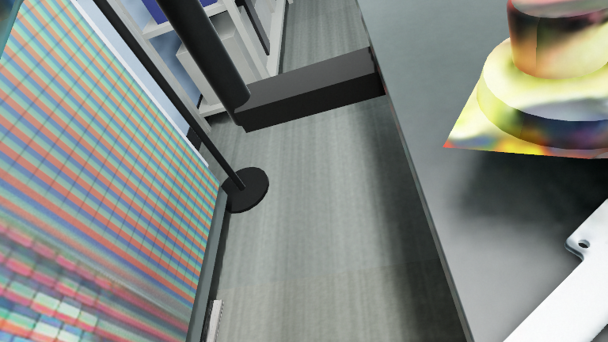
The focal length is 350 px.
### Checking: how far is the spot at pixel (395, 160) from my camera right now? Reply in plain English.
Somewhere near 1236 mm.

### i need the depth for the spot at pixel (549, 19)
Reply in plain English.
Roughly 122 mm.

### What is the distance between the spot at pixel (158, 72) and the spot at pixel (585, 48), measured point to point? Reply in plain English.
Just about 1037 mm.

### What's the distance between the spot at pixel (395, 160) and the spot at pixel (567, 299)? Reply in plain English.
1115 mm

